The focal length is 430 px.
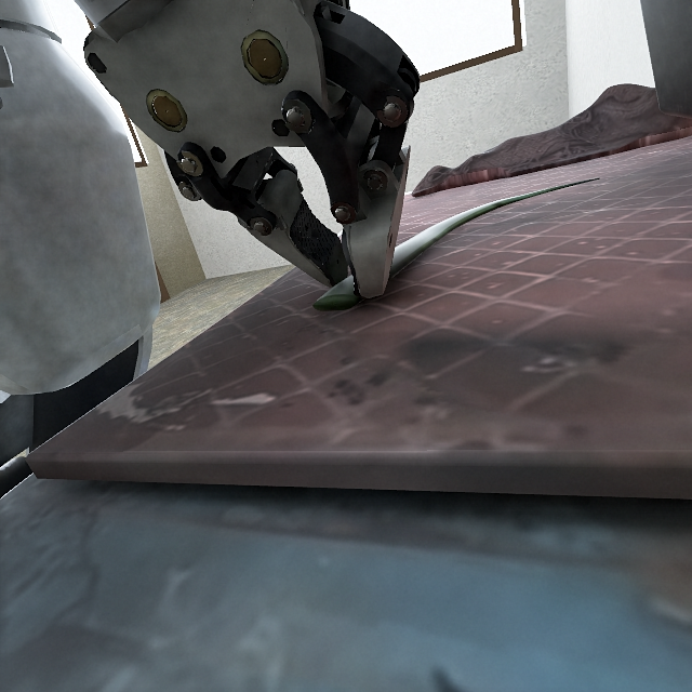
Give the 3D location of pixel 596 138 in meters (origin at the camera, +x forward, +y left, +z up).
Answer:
(0.425, -0.246, 0.204)

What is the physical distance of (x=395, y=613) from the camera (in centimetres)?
7.1

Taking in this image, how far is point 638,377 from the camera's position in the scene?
0.085m

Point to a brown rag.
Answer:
[606, 130]

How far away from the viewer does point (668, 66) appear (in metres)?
0.280

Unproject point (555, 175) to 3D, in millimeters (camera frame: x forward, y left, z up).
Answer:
(373, -180, 147)

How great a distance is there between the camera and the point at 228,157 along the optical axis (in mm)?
142

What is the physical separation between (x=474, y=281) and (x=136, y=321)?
255 millimetres

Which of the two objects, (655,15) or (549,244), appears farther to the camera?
(655,15)

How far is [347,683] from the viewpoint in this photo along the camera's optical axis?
0.063 meters

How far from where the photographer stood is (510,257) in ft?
0.595

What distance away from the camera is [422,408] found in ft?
0.308

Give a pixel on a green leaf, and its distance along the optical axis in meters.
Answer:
(413, 251), 0.217 meters

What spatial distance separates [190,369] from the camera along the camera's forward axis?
153 mm

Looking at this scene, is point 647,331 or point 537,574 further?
point 647,331

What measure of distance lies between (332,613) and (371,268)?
108mm

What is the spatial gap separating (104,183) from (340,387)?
0.834ft

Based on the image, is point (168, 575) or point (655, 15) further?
point (655, 15)

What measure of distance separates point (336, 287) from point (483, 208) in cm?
15.9
